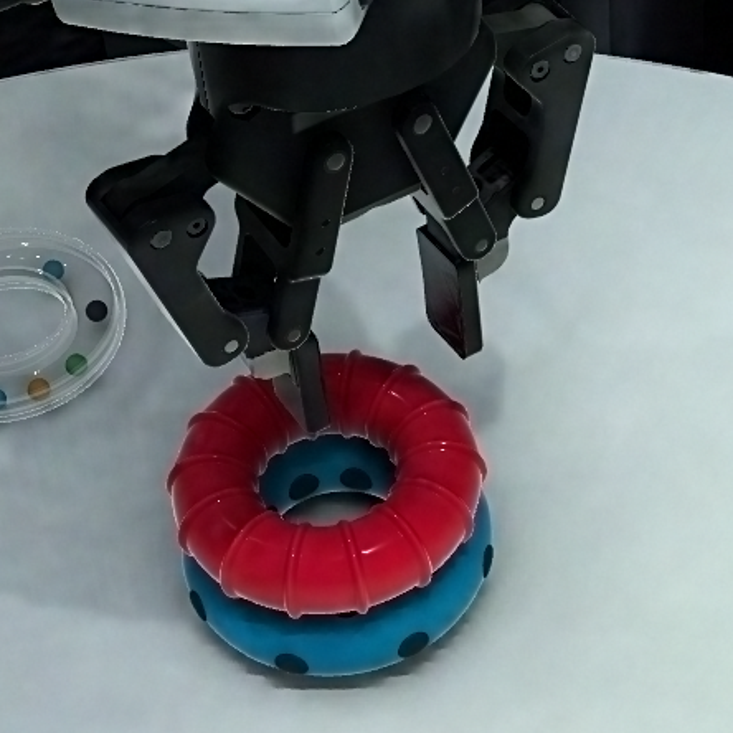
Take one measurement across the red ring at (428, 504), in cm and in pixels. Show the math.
Actual size ≈ 9.2 cm
Opposite edges: (176, 525), (478, 449)
Size in pixels = √((478 − 176)² + (525 − 449)²) = 311 px
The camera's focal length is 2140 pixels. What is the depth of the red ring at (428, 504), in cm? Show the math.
Distance = focal length × actual size ÷ size in pixels = 2140 × 9.2 ÷ 311 = 63.3 cm
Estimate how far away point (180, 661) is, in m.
0.656
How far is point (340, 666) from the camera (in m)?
0.635
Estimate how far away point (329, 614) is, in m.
0.633
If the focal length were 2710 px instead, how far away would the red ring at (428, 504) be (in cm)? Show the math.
Distance = focal length × actual size ÷ size in pixels = 2710 × 9.2 ÷ 311 = 80.2 cm
